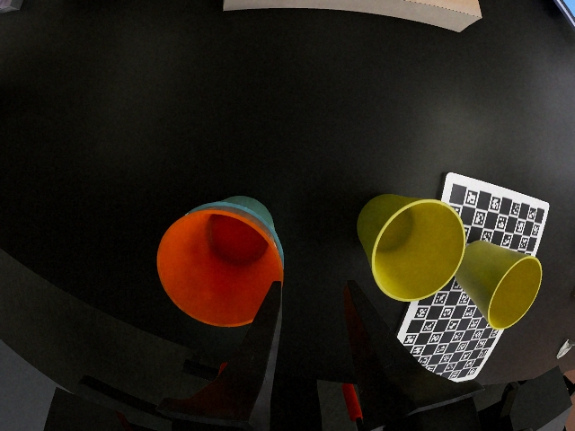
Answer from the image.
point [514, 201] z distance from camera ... 23.9cm
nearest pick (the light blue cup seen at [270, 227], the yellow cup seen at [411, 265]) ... The light blue cup
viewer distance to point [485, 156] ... 23.3cm
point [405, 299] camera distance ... 18.1cm
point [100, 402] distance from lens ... 21.7cm
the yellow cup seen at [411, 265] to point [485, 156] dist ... 15.3cm
